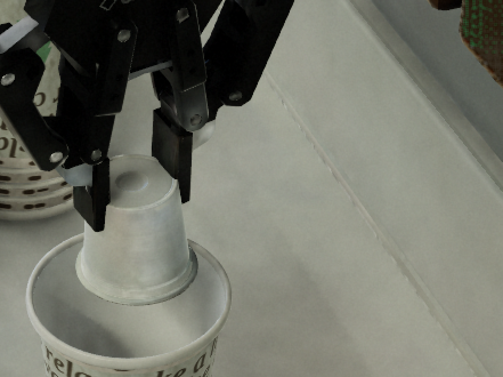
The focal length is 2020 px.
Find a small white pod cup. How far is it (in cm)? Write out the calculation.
Position in the image: (129, 249)
Opposite edges: (128, 304), (159, 162)
Apparent size = √((159 - 128)² + (304 - 162)²) = 145 px
Physical size ≈ 6.0 cm
Depth = focal length · physical size / apparent size = 2020 · 6.0 / 145 = 83.6 cm
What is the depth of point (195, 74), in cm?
79.0
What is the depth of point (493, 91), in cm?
95.6
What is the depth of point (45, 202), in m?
1.092
